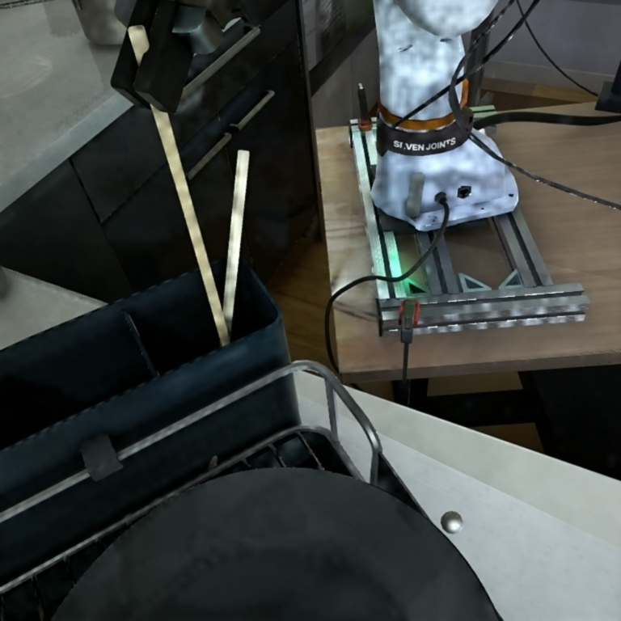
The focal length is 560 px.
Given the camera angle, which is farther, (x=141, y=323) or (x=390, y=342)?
(x=390, y=342)

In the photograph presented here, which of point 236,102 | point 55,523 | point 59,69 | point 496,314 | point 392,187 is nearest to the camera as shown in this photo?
point 55,523

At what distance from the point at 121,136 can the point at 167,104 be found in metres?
0.856

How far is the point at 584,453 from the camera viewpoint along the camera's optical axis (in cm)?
116.6

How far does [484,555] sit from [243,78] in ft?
3.858

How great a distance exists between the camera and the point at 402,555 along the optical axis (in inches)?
11.03

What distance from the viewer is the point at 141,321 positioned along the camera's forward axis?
0.366 metres

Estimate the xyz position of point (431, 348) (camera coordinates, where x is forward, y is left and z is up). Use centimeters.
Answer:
(74.7, -16.0, -5.0)

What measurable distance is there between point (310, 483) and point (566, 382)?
1125 mm

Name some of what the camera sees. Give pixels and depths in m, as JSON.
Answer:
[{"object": "wooden utensil", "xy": [230, 282], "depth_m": 0.360}]

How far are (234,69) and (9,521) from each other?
3.758ft

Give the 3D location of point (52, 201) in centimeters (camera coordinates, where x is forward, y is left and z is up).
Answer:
(90.8, 41.7, 17.5)

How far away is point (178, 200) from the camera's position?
3.968 ft

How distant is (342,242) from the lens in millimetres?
902

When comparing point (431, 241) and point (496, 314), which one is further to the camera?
point (431, 241)

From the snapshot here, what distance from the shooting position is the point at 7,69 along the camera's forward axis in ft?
3.434

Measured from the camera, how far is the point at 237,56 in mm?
1254

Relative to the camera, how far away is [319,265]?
194.1cm
